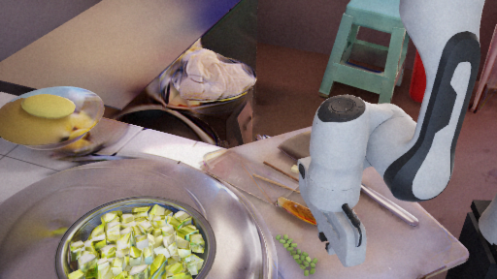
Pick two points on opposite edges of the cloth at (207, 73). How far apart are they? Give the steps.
True size ≈ 20.0 cm
Edge pixels: (182, 73), (248, 73)
Size in pixels = 248 − 182 = 66 px
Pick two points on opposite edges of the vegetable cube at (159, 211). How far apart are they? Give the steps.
True size ≈ 3.1 cm
Edge pixels: (149, 213), (167, 210)
Size in pixels = √((167 − 149)² + (213 − 210)²) = 18 px
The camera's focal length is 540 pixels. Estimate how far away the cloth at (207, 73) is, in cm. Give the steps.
Distance from the camera = focal length × true size / size in pixels = 540 × 20.0 / 66 = 163.6 cm
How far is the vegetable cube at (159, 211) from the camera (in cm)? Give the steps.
Distance from the camera = focal length × true size / size in pixels = 540 × 3.1 / 18 = 93.0 cm
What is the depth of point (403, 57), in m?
2.713
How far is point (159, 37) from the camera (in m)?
1.782
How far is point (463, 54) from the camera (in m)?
0.702
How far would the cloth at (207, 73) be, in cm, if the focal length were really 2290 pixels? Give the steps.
Distance from the camera = focal length × true size / size in pixels = 2290 × 20.0 / 66 = 693.9 cm
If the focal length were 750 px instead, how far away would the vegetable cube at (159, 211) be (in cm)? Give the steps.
Distance from the camera = focal length × true size / size in pixels = 750 × 3.1 / 18 = 129.2 cm
